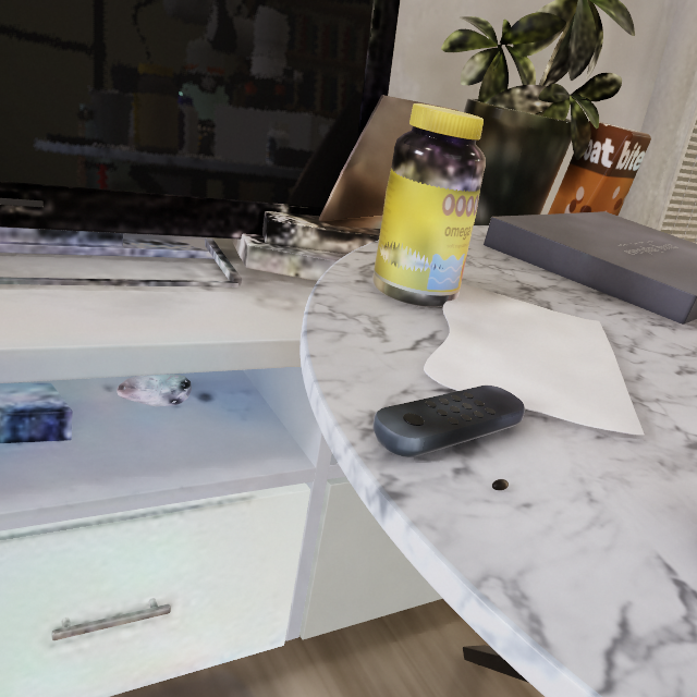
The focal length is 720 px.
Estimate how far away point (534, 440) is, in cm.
43.9
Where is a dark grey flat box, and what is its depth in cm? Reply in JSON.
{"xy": [616, 243], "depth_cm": 88.6}
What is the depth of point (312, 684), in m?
1.116
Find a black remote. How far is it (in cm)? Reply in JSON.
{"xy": [474, 411], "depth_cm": 42.4}
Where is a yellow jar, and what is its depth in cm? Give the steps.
Pixel: (443, 200)
Edge pixels: (411, 303), (444, 134)
Span in the image = sqrt((444 - 411)^2 + (303 - 134)^2) = 172 px
Actual span: about 14.1 cm
Depth = focal length * actual span / span in the image = 720 * 14.1 / 172 = 59.0 cm
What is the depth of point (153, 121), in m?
0.924
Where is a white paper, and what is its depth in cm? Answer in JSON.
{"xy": [555, 380], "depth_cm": 52.6}
